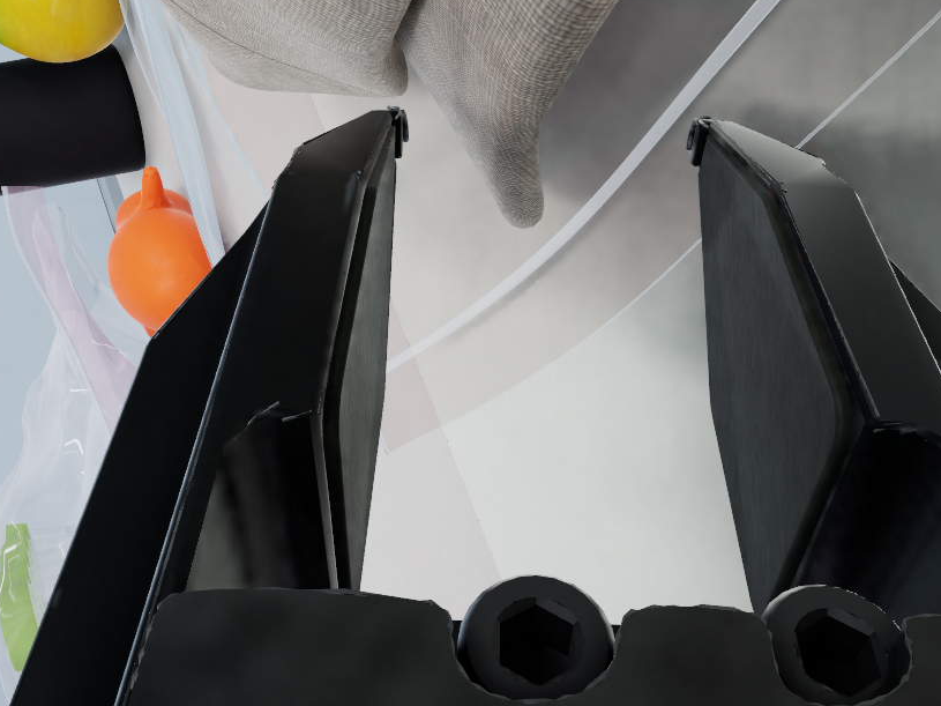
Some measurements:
- How far does the hand need to go straight ahead to be even with the surface at (642,505) (millimeters)?
- 7 millimetres.
- How far does the hand need to go straight ahead to be even with the surface at (385,53)?
[1] 11 millimetres [2] 24 millimetres [3] 53 millimetres
- 2
- how far left-right is the surface at (642,505) relative to the hand
Measure in millimeters.
- 20 millimetres right.
